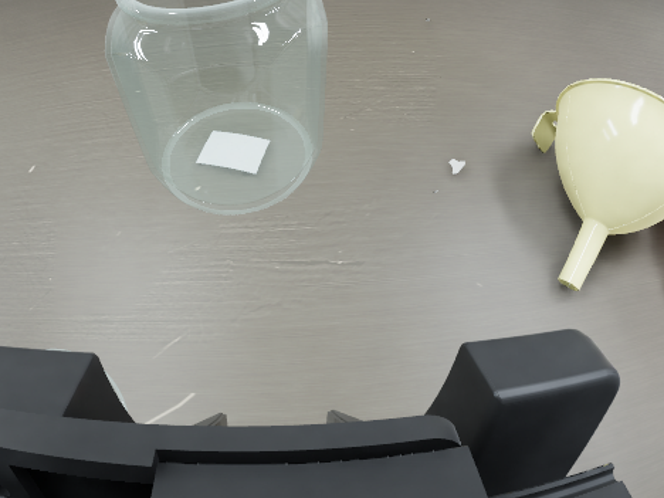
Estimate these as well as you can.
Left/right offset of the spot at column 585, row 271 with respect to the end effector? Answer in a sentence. For the fingers to line up with the spot at column 585, row 271, the hand should shift 0.189 metres to the right.
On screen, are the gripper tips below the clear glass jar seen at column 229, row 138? Yes.
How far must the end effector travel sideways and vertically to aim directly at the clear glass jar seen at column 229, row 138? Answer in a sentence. The horizontal and vertical correction to target the clear glass jar seen at column 229, row 138 is 0.022 metres to the left and 0.071 metres up.
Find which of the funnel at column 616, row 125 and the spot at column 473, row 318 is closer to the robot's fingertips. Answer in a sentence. Of the funnel and the spot at column 473, row 318, the fingers are closer to the spot at column 473, row 318.
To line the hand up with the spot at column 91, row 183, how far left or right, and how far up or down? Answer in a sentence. The lateral and vertical move bringing the gripper in line with the spot at column 91, row 183 is 0.129 metres to the left and 0.021 metres up.
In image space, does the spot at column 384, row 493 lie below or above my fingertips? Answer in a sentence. The spot at column 384, row 493 appears below the fingertips in the frame.
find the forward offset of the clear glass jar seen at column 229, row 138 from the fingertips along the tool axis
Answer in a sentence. Counting only the direction the gripper points, the clear glass jar seen at column 229, row 138 is ahead of the jaw tips by 0.114 metres.
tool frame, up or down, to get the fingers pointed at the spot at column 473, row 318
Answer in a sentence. For pointing at the spot at column 473, row 318, the required vertical shift in the gripper frame is down.
